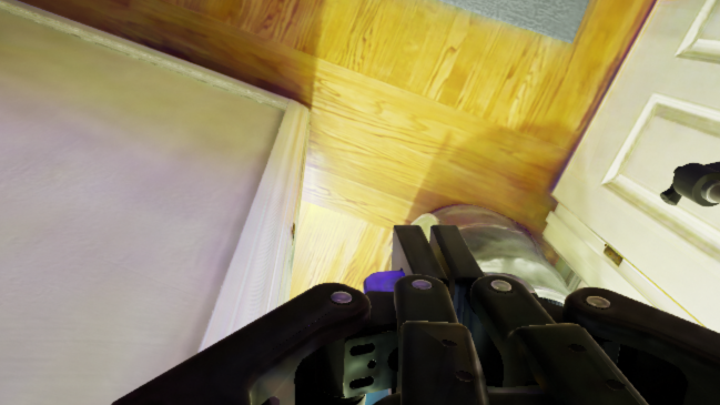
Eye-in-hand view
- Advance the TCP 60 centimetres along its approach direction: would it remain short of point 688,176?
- no
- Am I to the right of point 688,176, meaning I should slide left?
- no
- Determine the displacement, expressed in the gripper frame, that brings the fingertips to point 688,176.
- 23.5 centimetres right, 4.3 centimetres down, 23.8 centimetres forward
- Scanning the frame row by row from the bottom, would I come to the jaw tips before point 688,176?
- yes
